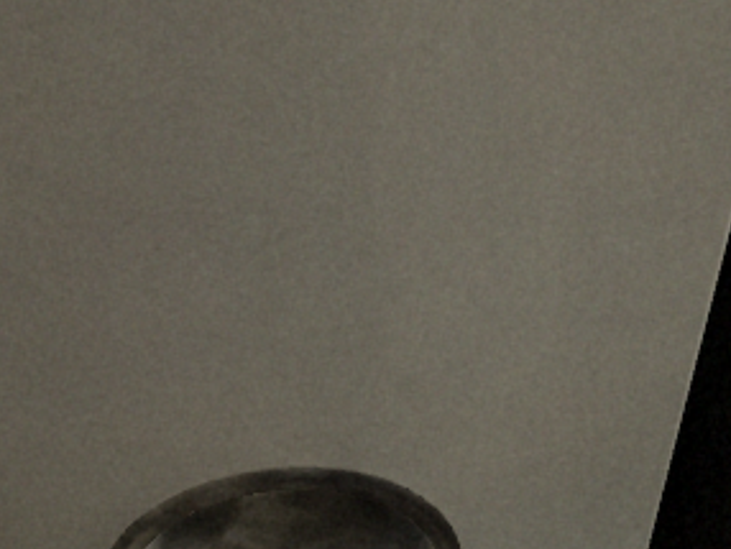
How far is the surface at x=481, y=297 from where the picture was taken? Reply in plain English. It's 13.9 centimetres away.
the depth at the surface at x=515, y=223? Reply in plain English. Its depth is about 13.2 centimetres.
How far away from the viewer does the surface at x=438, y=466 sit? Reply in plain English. Approximately 16.1 centimetres.
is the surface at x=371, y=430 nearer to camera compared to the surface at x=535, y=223 No
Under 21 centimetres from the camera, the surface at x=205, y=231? Yes
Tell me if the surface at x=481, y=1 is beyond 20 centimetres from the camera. No
